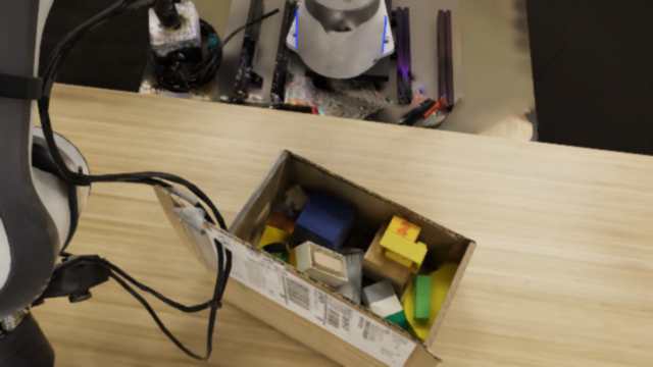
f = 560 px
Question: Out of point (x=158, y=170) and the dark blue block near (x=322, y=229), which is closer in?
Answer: dark blue block near (x=322, y=229)

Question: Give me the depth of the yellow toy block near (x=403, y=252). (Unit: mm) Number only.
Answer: 581

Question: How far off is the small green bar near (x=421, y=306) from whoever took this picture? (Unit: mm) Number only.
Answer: 592

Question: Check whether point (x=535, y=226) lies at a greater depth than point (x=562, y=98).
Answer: No.

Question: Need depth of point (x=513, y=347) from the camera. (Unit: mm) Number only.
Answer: 626

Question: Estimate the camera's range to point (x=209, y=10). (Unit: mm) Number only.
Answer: 1062

